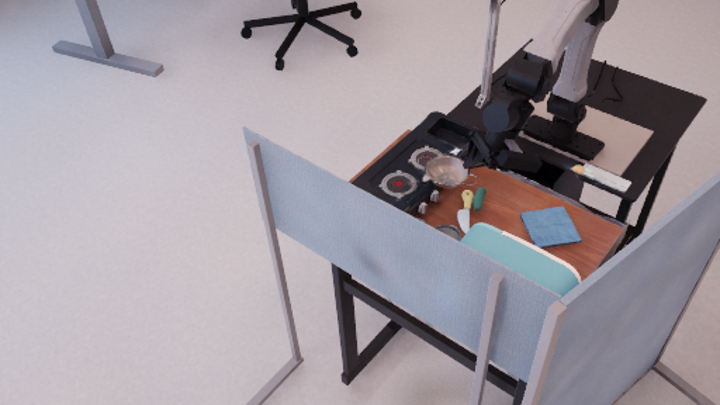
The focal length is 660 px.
how far away is the blue rag at pixel (x=550, y=228) from the camera in this shot
(Unit: meters)
1.46 metres
how far away is the silver metal pan at pixel (x=446, y=169) from the camera in this shot
(Unit: meters)
1.49 metres
how far away is the point at (x=333, y=241) from the camera in this shot
(Unit: meters)
1.48 metres
